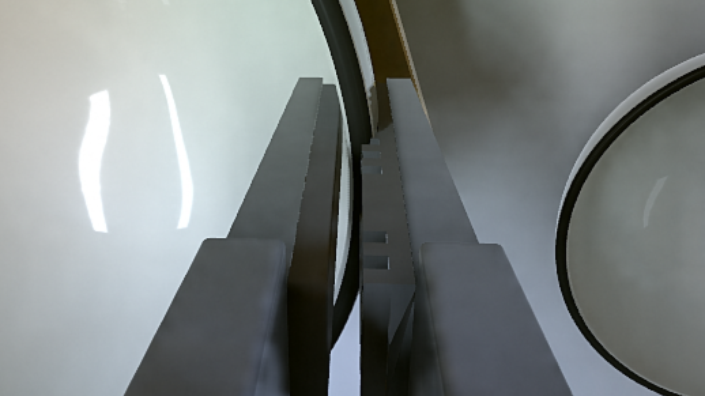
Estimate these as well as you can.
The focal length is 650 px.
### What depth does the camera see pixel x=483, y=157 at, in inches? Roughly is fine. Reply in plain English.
The camera sees pixel x=483, y=157 at a depth of 10 in.

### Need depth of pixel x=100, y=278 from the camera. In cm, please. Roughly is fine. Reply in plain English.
From where the picture was taken, pixel x=100, y=278 is about 14 cm away.

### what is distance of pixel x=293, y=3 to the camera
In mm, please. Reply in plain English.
Along the camera's viewing axis, pixel x=293, y=3 is 109 mm out.

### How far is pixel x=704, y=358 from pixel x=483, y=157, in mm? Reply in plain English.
Taking depth into account, pixel x=704, y=358 and pixel x=483, y=157 are 100 mm apart.

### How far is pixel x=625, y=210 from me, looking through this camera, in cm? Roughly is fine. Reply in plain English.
From the viewpoint of this photo, pixel x=625, y=210 is 23 cm away.

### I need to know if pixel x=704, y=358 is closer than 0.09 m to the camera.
No.

